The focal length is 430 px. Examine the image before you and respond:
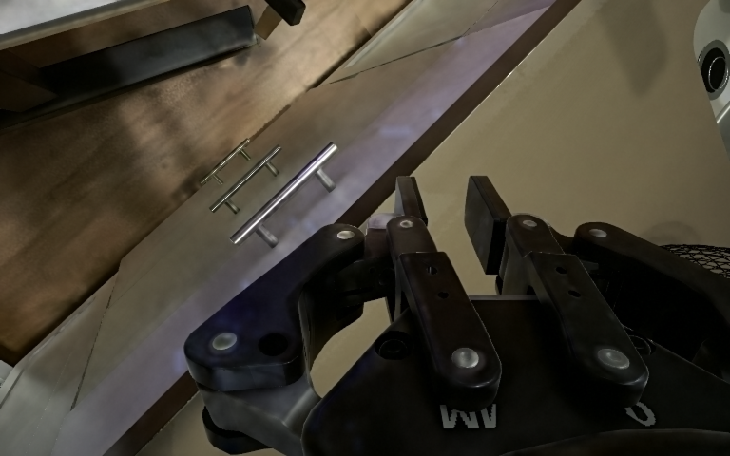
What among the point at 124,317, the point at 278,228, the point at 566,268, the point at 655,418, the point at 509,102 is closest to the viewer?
the point at 655,418

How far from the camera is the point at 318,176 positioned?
0.40m

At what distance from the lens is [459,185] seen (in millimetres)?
323

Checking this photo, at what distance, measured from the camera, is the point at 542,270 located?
101 mm

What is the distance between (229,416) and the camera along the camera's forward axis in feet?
0.29

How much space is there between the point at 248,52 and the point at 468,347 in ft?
3.81

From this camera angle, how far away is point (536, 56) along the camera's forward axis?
332mm

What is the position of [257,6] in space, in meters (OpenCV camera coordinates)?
(-0.272, -0.560, 1.084)

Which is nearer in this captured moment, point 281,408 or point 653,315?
point 281,408

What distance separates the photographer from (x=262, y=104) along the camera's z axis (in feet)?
3.71

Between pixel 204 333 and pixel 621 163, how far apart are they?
415 millimetres

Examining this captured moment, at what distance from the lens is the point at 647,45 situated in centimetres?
38.2

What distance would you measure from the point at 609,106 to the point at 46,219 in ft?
3.67

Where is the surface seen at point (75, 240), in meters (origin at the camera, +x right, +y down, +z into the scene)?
(-0.678, 0.030, 1.008)

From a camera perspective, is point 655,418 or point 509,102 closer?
point 655,418

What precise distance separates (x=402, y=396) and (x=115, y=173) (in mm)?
1126

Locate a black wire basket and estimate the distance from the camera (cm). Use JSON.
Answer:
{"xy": [708, 247], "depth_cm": 38.4}

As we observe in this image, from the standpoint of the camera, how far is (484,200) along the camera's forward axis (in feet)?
0.48
